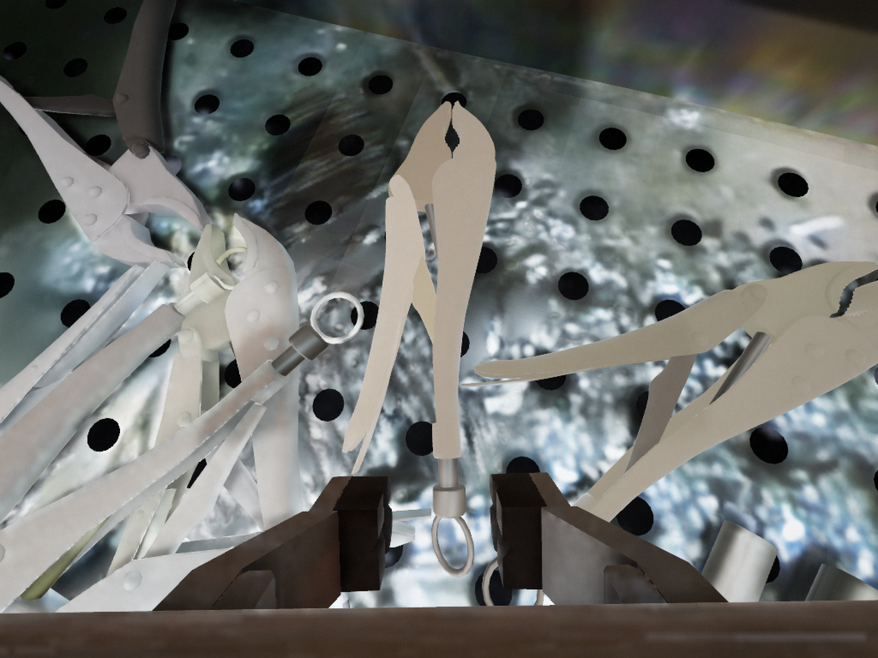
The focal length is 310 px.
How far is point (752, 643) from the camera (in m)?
0.028
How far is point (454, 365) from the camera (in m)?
0.147
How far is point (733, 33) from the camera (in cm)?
16.1
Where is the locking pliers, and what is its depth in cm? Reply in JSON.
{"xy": [458, 209], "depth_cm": 16.7}
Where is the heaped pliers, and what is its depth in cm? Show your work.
Position in the image: (28, 447)
Edge pixels: (54, 342), (108, 396)
Apparent size = sqrt((108 - 54)**2 + (396 - 342)**2) = 76 px
True size ~ 3.6 cm
Depth = focal length * true size / apparent size = 310 * 3.6 / 76 = 14.7 cm
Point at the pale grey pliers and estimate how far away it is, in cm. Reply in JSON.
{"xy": [126, 199], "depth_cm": 17.4}
